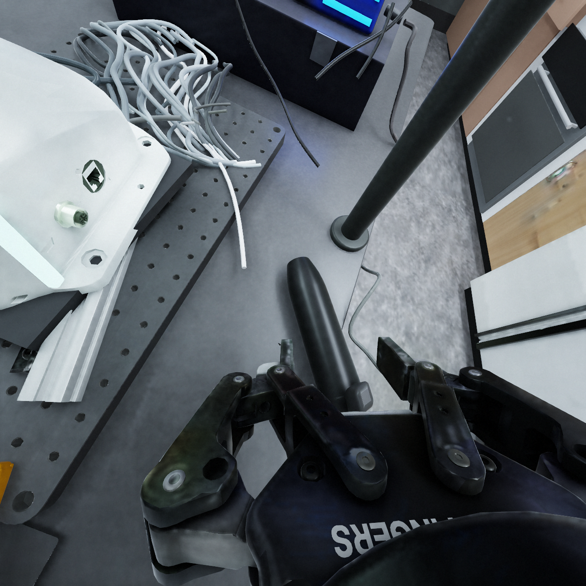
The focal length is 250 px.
The spot at x=289, y=236 is at a depth of 11.8 inches.
The segment joining the spot at x=212, y=206 and the black cylinder at x=319, y=322 has a length of 6.8 inches.
Depth-wise, the spot at x=294, y=174 exceeds the spot at x=212, y=206 by 2.7 inches.
A string stretched from the spot at x=250, y=155 to the spot at x=289, y=236 would measure 4.6 inches.
distance from the spot at x=294, y=174 to the spot at x=80, y=280 is roughly 10.7 inches
As for the black cylinder at x=319, y=322 and the spot at x=439, y=271, the farther away is the spot at x=439, y=271.
